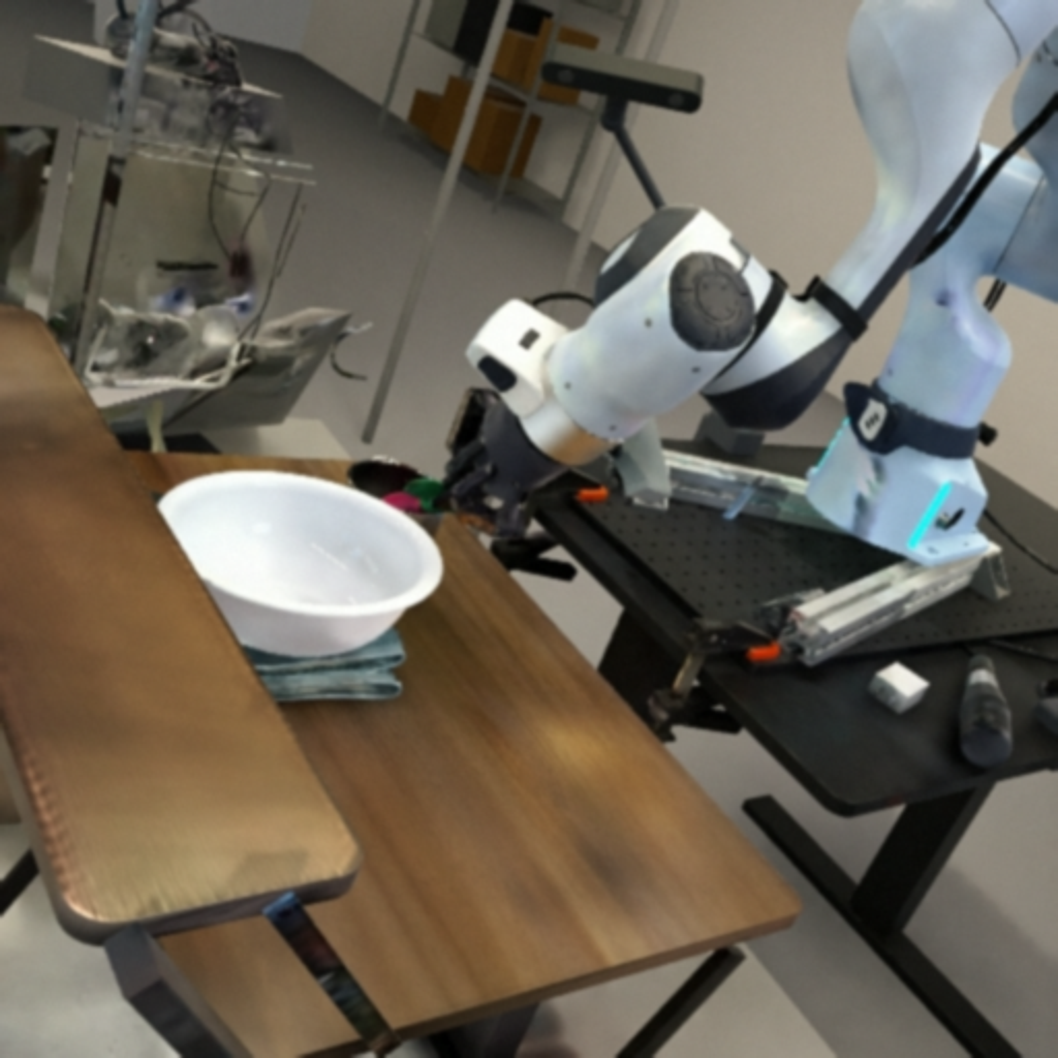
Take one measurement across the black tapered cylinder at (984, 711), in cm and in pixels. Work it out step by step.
Actual size ≈ 4.1 cm
Edge pixels: (961, 711), (1010, 711)
Size in pixels = 1010 − 961 = 49 px
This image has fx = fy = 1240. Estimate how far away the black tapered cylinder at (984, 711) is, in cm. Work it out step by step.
Depth = focal length × actual size / size in pixels = 1240 × 4.1 / 49 = 103.8 cm
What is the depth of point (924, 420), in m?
1.225
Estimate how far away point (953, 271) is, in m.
1.178
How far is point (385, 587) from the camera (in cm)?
96.2
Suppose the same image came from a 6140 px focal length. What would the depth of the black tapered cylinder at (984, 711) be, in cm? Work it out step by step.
Depth = focal length × actual size / size in pixels = 6140 × 4.1 / 49 = 513.8 cm
